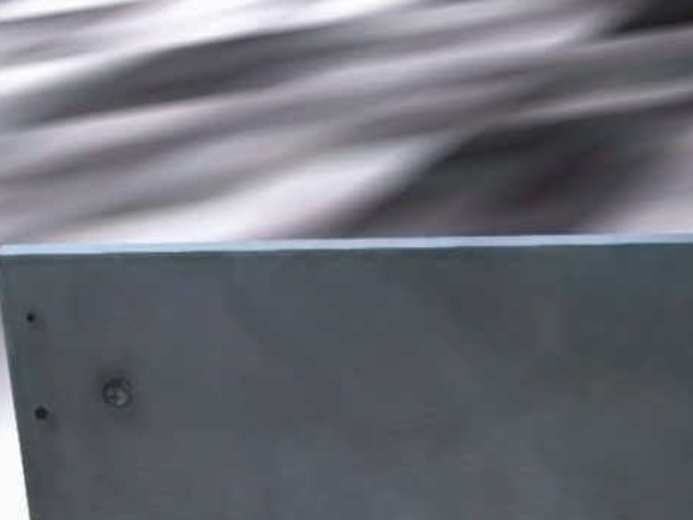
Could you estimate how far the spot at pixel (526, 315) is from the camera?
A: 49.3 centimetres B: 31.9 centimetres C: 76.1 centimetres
C
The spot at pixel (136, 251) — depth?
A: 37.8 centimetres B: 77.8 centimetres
B
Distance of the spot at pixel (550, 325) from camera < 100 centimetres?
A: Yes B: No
A
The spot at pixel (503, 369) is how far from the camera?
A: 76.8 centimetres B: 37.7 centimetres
A
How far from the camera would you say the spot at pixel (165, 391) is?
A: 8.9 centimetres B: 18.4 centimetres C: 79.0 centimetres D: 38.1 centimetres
C
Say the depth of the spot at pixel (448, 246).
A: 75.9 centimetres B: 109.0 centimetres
A
